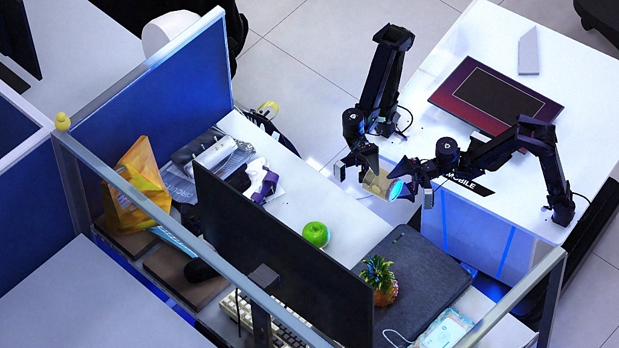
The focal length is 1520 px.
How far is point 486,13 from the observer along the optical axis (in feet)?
16.172

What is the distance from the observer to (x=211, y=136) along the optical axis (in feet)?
14.933

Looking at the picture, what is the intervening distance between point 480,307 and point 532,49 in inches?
38.19

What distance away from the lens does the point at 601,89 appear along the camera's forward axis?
472.8cm

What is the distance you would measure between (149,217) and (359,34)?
1.770 m

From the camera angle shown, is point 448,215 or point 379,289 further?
point 448,215

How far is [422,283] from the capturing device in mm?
4288

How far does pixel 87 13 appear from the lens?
16.332ft

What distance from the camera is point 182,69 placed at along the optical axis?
14.344 feet

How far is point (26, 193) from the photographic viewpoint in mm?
4185

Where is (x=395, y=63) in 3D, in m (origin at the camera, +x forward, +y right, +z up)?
(4.407, 0.248, 0.320)

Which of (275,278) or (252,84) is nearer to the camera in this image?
(275,278)

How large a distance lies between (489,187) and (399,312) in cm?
52.6

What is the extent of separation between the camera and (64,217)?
4.398 metres

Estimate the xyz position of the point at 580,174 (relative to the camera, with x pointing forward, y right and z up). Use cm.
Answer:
(453.2, 80.7, -0.3)

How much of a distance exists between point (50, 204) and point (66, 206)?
0.075 metres

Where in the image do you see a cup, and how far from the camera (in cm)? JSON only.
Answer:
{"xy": [387, 188], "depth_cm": 422.0}

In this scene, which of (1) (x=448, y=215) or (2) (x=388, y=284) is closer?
(2) (x=388, y=284)

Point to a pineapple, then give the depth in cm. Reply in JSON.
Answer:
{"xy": [386, 290], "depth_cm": 416.6}

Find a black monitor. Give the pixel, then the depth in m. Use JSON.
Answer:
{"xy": [263, 246], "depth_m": 3.896}
